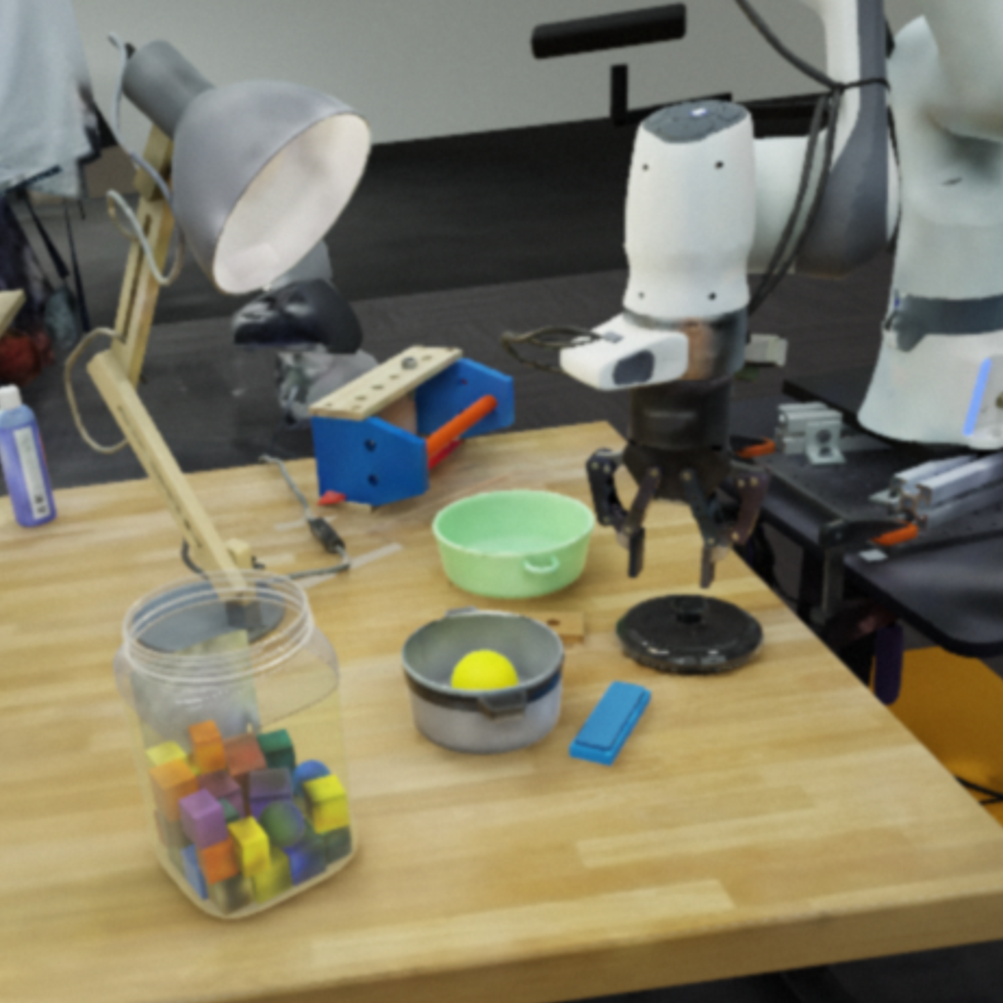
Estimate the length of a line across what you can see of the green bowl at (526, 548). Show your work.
Real size ≈ 13.9 cm
Edges: (439, 544), (587, 544)
Size in pixels = 587 - 439 = 148 px
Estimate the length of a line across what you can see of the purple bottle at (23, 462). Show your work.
Real size ≈ 13.9 cm
Edges: (10, 410), (39, 524)
Size in pixels = sqrt((39 - 10)^2 + (524 - 410)^2) = 118 px
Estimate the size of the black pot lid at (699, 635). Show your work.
Real size ≈ 12.1 cm
Edges: (614, 635), (764, 635)
Size in pixels = 764 - 614 = 150 px
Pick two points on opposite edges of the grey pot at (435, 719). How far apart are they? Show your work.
Real size ≈ 11.8 cm
Edges: (404, 680), (561, 680)
Size in pixels = 561 - 404 = 157 px
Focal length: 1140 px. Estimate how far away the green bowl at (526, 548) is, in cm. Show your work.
Distance = focal length * real size / size in pixels = 1140 * 13.9 / 148 = 107.1 cm
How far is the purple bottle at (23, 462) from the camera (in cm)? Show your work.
Distance = focal length * real size / size in pixels = 1140 * 13.9 / 118 = 134.3 cm
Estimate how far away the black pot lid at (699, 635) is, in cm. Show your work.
Distance = focal length * real size / size in pixels = 1140 * 12.1 / 150 = 92.0 cm
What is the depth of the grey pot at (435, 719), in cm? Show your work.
Distance = focal length * real size / size in pixels = 1140 * 11.8 / 157 = 85.7 cm
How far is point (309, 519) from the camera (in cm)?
127.9
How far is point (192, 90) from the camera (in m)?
0.79
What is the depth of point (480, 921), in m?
0.71
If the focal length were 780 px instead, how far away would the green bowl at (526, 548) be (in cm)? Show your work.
Distance = focal length * real size / size in pixels = 780 * 13.9 / 148 = 73.3 cm
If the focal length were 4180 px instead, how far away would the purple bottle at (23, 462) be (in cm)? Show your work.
Distance = focal length * real size / size in pixels = 4180 * 13.9 / 118 = 492.4 cm
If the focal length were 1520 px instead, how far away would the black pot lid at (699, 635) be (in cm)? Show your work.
Distance = focal length * real size / size in pixels = 1520 * 12.1 / 150 = 122.6 cm
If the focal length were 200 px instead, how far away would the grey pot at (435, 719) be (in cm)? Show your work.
Distance = focal length * real size / size in pixels = 200 * 11.8 / 157 = 15.0 cm
